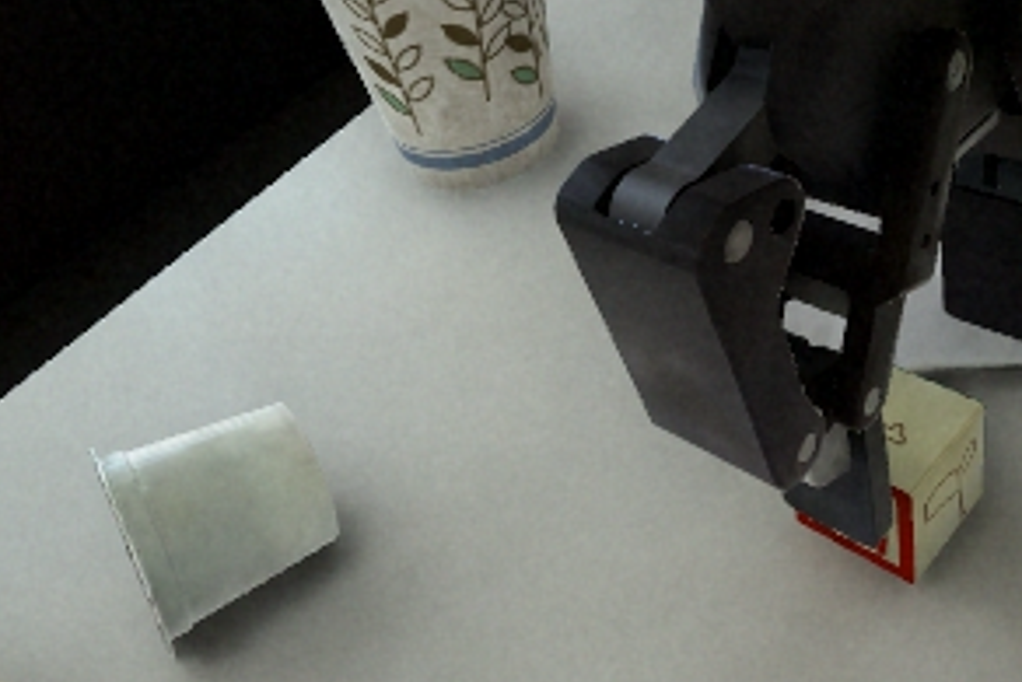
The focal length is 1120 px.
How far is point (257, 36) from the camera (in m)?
1.010
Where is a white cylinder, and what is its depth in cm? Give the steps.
Pixel: (271, 491)
Edge pixels: (128, 552), (325, 476)
Size in pixels = sqrt((325 - 128)^2 + (552 - 476)^2) = 211 px
Real size: about 4.6 cm
Distance = focal length * real size / size in pixels = 1120 * 4.6 / 211 = 24.4 cm
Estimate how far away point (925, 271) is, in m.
0.178
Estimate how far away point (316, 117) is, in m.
1.006
